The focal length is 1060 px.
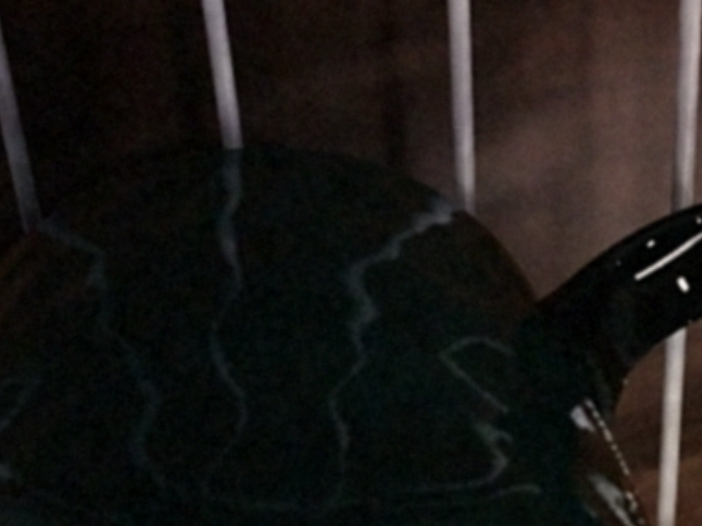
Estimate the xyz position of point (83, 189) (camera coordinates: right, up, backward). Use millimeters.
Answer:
(-43, 12, -168)

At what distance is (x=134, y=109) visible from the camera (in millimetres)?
164

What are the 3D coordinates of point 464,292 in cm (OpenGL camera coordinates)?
(1.2, -0.3, -11.3)

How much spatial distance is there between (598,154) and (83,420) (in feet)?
0.380

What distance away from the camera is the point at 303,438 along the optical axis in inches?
3.02

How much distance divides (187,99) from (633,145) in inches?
2.82

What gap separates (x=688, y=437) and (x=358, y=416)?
134 mm

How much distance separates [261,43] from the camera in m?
0.163

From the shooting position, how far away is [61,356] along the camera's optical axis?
9.6 cm

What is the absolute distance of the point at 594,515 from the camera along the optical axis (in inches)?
3.24

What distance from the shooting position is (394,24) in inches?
6.50

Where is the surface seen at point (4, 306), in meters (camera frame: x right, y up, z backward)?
(-0.040, -0.005, -0.118)

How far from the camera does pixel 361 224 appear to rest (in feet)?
0.391

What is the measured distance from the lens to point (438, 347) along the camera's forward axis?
0.097m

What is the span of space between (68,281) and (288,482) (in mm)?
50

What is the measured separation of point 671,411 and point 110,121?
0.096 m

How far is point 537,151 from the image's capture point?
0.576ft

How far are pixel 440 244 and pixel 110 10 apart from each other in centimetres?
6.8
